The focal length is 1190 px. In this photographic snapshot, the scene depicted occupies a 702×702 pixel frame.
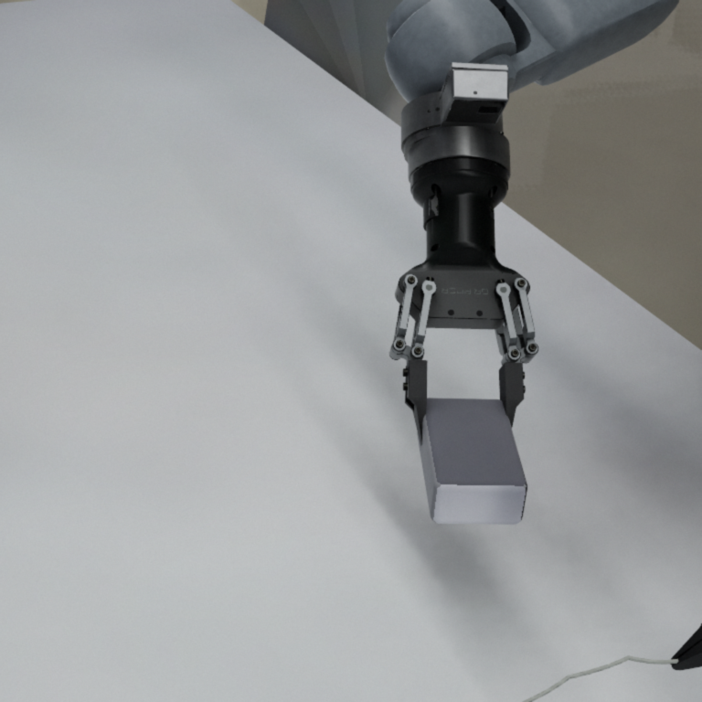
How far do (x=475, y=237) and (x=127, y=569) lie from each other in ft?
1.09

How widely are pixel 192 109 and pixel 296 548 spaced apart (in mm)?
881

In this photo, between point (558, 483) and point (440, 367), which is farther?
point (440, 367)

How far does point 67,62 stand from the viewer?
1.71m

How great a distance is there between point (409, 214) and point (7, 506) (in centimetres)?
62.5

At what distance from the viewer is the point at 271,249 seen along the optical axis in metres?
1.24

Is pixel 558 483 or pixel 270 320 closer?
pixel 558 483

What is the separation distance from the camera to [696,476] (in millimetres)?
946

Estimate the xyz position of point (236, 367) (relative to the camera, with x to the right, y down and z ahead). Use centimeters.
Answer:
(-10.0, 1.5, 104.3)

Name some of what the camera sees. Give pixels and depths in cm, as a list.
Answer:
- light grey cable [643, 660]: 66.7 cm
- small grey box [488, 484]: 74.8 cm

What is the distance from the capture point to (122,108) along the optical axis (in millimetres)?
1564

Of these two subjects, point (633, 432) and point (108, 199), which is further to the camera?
point (108, 199)

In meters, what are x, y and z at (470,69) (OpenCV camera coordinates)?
(0.080, -0.188, 0.795)

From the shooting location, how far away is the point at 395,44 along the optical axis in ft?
2.86

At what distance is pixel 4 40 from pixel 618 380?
1.15m

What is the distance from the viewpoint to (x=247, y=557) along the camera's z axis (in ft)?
2.74

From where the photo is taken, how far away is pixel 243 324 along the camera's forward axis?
3.635 ft

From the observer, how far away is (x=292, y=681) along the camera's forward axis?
74.0 centimetres
